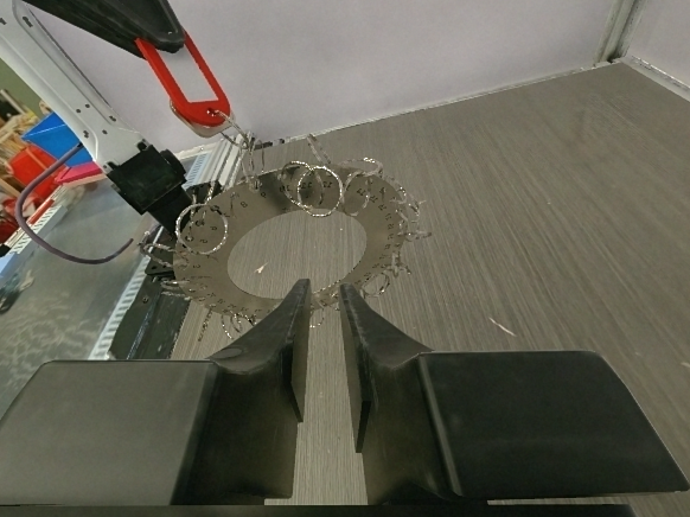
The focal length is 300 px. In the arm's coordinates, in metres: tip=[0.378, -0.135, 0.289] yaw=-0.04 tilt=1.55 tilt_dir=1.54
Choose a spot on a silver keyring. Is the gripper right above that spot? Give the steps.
Silver keyring: pixel (215, 286)
Spot straight below the gripper: (381, 386)
Gap right in the image: about -0.072 m
Gap up in the image: about 0.017 m
Image right, in the arm's axes = (cos(yaw), sin(yaw)) = (cos(-0.04), sin(-0.04)) = (0.999, -0.040)
Image up, in the arm's axes = (-sin(yaw), cos(yaw)) = (0.040, 0.999)
Move = gap right * image right + gap up * image up = -0.072 * (0.999, -0.040) + 0.017 * (0.040, 0.999) = (-0.071, 0.020) m
Goal = tip + move = (0.378, -0.135) + (-0.071, 0.020) = (0.307, -0.115) m
Length of the move = sqrt((-0.071)^2 + 0.020^2) = 0.074 m
Lined up (within 0.02 m)? 0.074 >= 0.02, so no
